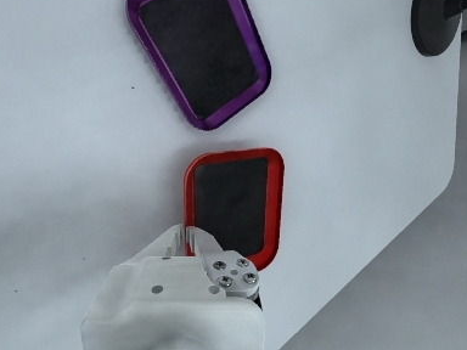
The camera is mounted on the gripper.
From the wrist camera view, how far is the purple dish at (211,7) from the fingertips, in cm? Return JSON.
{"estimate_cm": 16.2}

